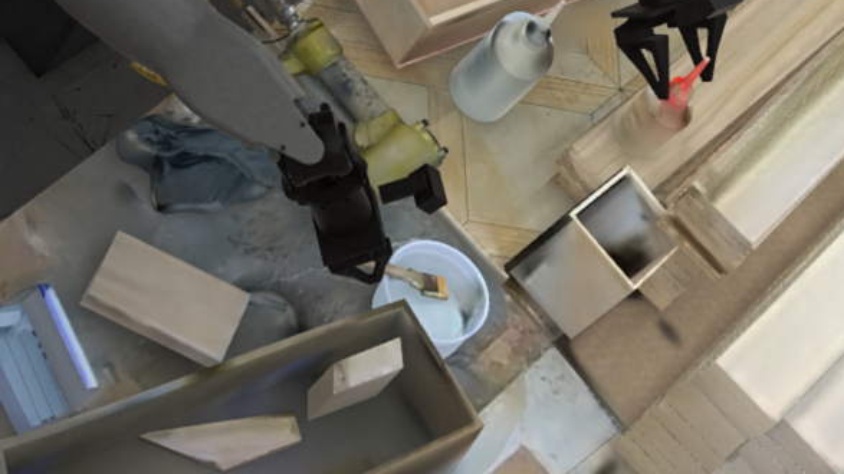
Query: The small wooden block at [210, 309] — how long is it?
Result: I'd guess 0.15 m.
